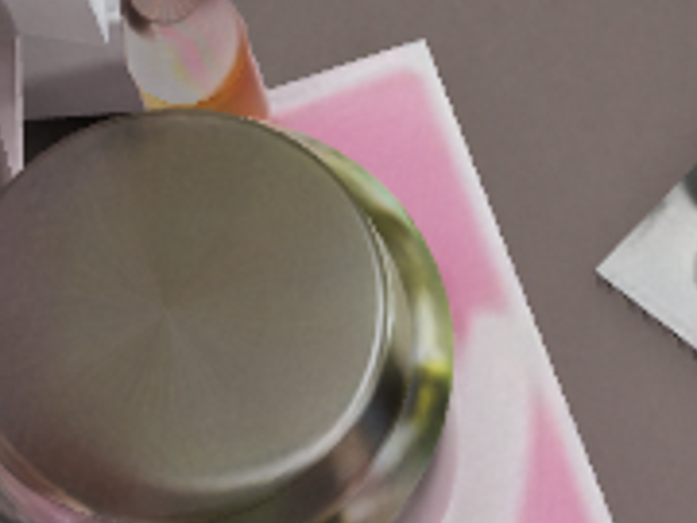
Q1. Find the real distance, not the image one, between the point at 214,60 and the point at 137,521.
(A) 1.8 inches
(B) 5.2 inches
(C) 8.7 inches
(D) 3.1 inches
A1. D

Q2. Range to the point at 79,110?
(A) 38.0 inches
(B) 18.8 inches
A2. A

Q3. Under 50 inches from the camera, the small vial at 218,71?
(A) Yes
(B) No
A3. A

